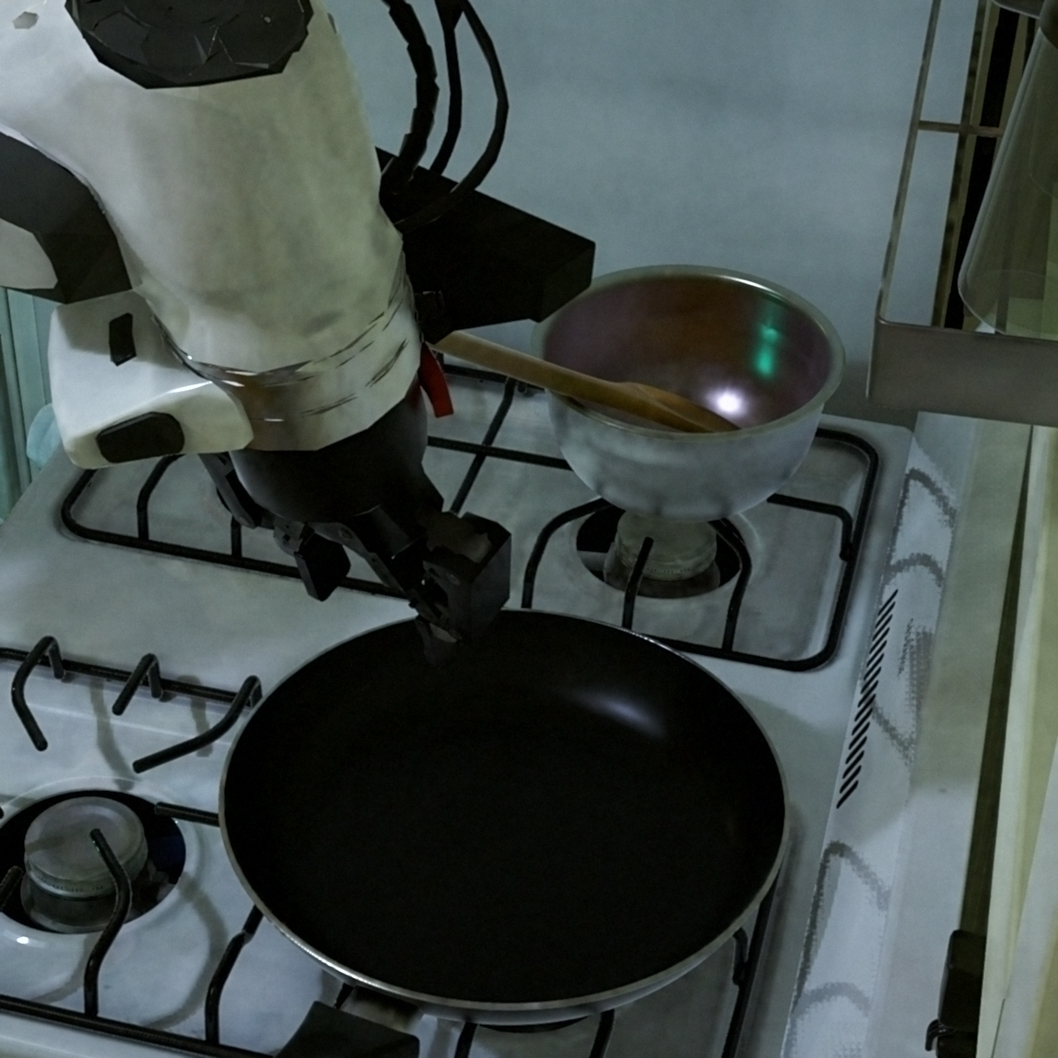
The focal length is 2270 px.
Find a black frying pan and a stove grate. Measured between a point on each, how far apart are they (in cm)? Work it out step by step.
Black frying pan: pixel (427, 788), depth ≈ 111.6 cm
Stove grate: pixel (122, 1029), depth ≈ 102.9 cm
Offset in the image plane ≈ 16.7 cm
Depth offset = 111.6 - 102.9 = 8.7 cm
Straight-line distance = √(offset in the image plane² + depth offset²) = √(16.7² + 8.7²) = 18.8 cm
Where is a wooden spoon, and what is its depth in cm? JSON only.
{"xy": [480, 355], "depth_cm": 115.8}
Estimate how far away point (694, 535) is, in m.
1.345
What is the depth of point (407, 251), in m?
0.833
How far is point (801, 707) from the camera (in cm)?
121.5
